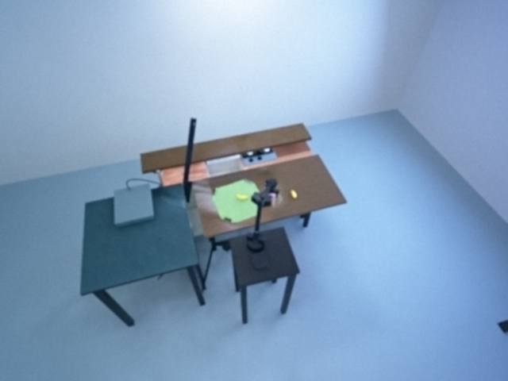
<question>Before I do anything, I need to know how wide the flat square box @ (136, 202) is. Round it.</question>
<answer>Just about 0.2m.</answer>
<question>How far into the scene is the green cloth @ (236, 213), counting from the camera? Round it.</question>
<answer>1.9m from the camera.</answer>
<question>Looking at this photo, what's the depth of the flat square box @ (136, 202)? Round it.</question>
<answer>Somewhere near 1.9m.</answer>
